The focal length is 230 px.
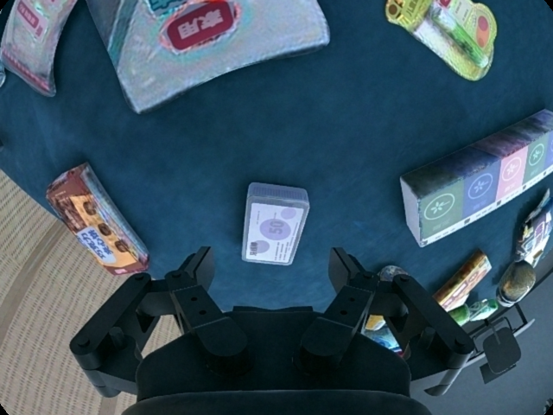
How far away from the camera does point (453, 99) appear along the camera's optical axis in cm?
16.4

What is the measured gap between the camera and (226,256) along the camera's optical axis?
0.287 metres

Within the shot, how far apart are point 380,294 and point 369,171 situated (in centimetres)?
14.6

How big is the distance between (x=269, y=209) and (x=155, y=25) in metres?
0.184

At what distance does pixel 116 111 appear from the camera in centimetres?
16.9

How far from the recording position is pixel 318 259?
0.962 ft

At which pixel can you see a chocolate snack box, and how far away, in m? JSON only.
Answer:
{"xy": [86, 191], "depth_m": 0.179}

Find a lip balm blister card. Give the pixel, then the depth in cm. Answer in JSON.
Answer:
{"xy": [454, 35], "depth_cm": 11.5}

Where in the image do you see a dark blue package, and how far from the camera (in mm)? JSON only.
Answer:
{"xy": [535, 223], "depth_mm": 228}

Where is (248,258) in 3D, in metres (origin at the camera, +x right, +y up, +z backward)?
(-0.031, -0.056, -0.252)

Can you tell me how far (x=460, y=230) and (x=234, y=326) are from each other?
354mm

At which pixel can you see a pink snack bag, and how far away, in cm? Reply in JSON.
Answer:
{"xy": [47, 89], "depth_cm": 12.9}

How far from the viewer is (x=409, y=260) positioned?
305 millimetres

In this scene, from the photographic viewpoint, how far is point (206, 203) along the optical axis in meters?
0.236

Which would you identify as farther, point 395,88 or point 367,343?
point 395,88

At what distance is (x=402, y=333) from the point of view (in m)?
0.083

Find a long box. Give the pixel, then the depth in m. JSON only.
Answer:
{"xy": [448, 182], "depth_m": 0.177}

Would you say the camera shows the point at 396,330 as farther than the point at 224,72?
No

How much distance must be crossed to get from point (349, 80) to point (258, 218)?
146 millimetres

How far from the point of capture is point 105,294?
0.801 m

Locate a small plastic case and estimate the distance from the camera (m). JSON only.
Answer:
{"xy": [282, 216], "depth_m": 0.217}

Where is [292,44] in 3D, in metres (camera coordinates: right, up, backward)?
(0.011, 0.116, -0.138)
